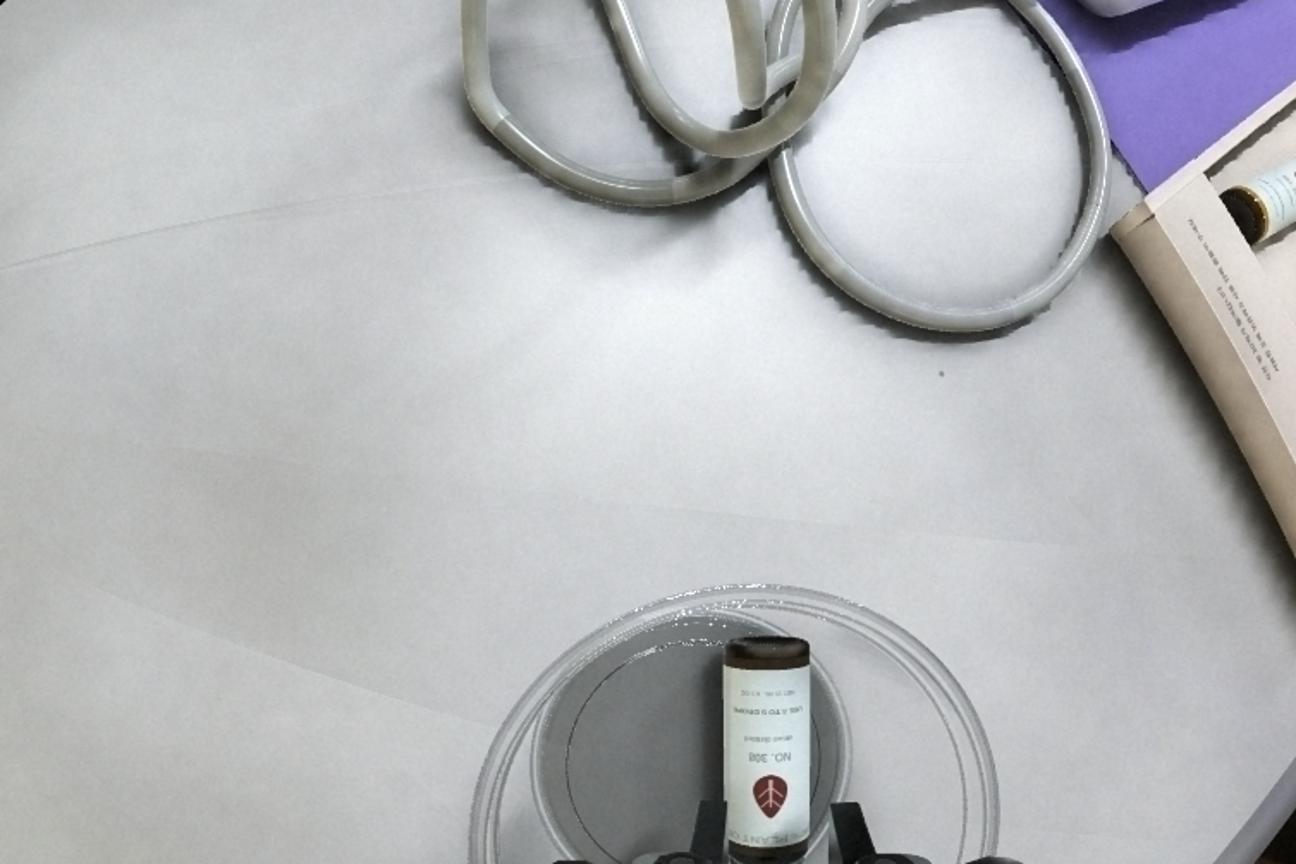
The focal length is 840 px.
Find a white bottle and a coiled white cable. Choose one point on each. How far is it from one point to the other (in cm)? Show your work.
White bottle: pixel (774, 663), depth: about 21.5 cm
Coiled white cable: pixel (767, 136), depth: about 21.3 cm
Offset across the image: about 13.9 cm
Depth offset = 21.5 - 21.3 = 0.2 cm
Total distance = sqrt(offset across the image^2 + depth offset^2) = sqrt(13.9^2 + 0.2^2) = 13.9 cm
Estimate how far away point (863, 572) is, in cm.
25.1
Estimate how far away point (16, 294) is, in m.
0.194
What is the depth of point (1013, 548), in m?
0.264
